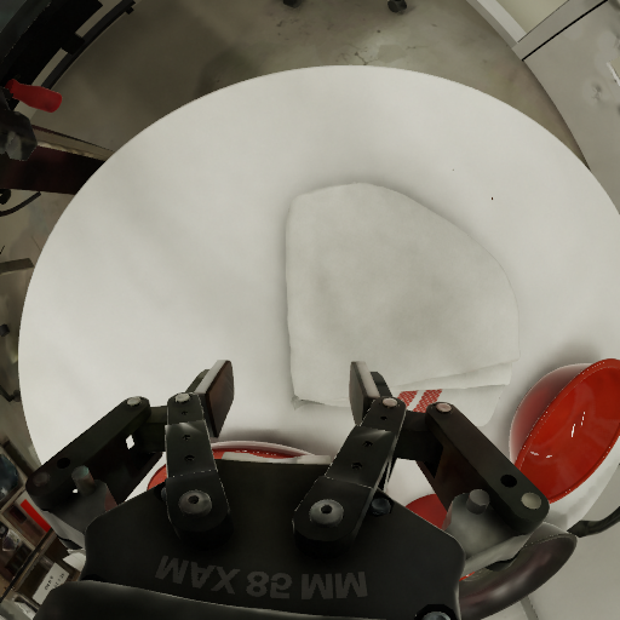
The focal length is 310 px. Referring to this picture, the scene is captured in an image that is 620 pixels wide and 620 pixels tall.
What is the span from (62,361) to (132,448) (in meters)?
0.236

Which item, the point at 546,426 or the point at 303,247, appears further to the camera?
the point at 546,426

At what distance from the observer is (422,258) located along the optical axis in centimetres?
17.6

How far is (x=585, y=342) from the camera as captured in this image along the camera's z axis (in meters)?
0.225

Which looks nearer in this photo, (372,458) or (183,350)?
(372,458)

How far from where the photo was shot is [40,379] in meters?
0.249

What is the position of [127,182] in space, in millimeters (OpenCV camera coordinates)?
(-147, -103, 202)

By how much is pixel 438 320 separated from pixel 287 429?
154mm

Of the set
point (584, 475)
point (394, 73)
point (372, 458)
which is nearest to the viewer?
point (372, 458)

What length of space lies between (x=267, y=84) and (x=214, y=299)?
0.558ft

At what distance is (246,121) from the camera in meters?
0.192

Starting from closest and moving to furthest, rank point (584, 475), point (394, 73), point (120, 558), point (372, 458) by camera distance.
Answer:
point (120, 558)
point (372, 458)
point (394, 73)
point (584, 475)

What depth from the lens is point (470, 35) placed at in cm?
72.0

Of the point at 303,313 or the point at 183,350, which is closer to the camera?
the point at 303,313

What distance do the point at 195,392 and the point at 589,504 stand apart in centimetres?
64.0

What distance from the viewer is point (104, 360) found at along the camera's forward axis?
0.239 metres

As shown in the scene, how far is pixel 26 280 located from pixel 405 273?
1.575 metres

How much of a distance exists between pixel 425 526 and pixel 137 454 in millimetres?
101

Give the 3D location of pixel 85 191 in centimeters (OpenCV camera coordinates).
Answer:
(-19.6, -10.3, 20.3)

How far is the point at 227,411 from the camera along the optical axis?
13.2 cm

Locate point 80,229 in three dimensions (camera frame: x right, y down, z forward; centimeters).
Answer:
(-20.2, -7.1, 21.1)

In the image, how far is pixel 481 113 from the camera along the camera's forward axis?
18.3 centimetres

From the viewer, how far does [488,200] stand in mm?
200
